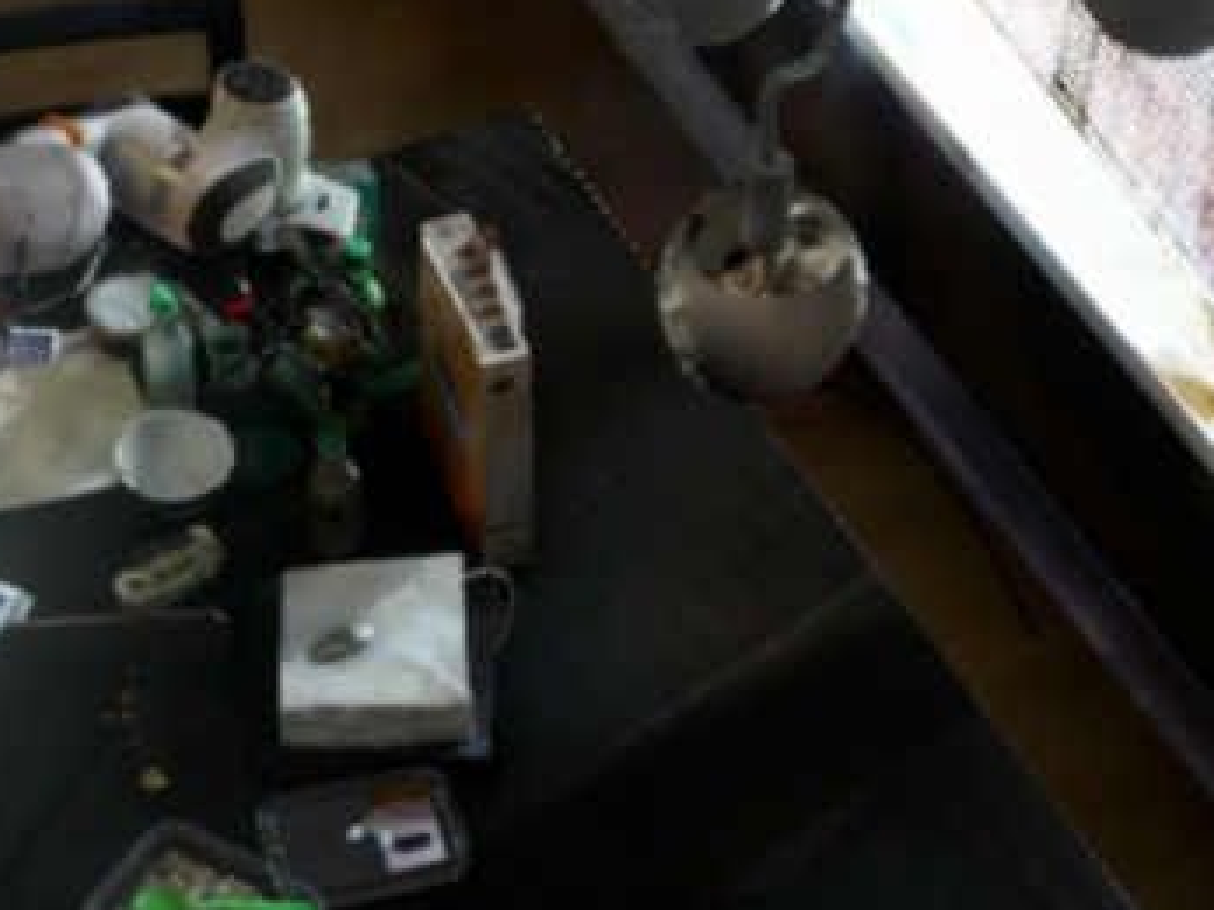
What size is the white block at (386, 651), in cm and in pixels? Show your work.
Real size: about 16.8 cm
Edge pixels: (280, 660), (465, 646)
Apparent size = sqrt((465 - 280)^2 + (660 - 646)^2) = 186 px
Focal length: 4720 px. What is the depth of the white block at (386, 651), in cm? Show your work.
Distance = focal length * real size / apparent size = 4720 * 16.8 / 186 = 426.3 cm
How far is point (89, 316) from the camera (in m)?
4.588
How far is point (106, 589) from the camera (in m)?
4.421
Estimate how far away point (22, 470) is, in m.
4.518
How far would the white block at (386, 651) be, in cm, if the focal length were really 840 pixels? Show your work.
Distance = focal length * real size / apparent size = 840 * 16.8 / 186 = 75.9 cm
